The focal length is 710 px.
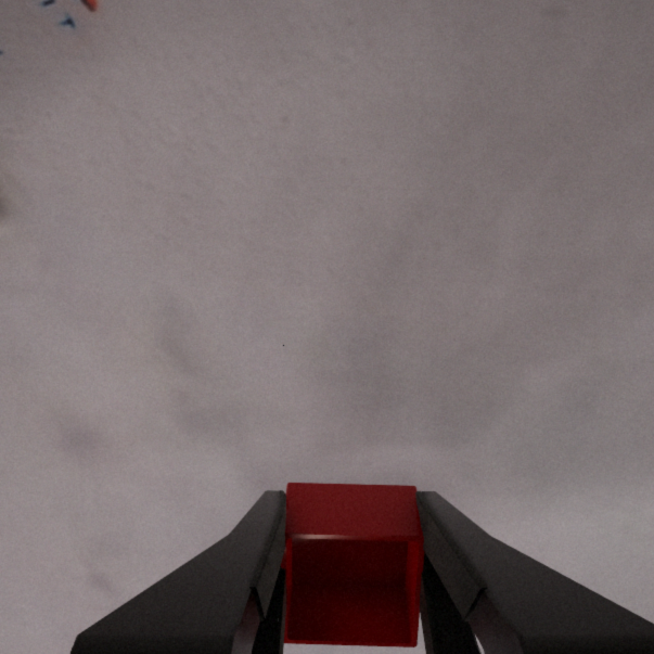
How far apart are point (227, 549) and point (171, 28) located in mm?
107

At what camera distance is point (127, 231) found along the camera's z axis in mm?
170

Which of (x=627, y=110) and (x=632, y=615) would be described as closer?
(x=632, y=615)

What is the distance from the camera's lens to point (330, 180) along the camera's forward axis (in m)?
0.163

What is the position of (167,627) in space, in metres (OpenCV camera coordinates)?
(-0.021, 0.040, 0.093)

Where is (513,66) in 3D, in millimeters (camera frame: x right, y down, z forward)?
(40, -56, 151)

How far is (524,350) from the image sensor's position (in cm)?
18.2

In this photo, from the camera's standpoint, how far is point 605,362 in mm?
183

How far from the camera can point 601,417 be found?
7.48 inches

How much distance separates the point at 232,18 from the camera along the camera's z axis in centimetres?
14.8

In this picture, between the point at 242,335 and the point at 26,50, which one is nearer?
the point at 26,50

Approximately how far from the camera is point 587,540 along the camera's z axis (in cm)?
20.9

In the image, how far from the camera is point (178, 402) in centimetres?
19.1

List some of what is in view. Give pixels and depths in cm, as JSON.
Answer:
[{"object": "red toy building brick", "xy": [356, 592], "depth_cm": 17.6}]

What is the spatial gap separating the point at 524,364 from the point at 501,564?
77mm

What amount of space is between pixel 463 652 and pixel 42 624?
0.505 feet

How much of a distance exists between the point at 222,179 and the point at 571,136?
3.11 inches
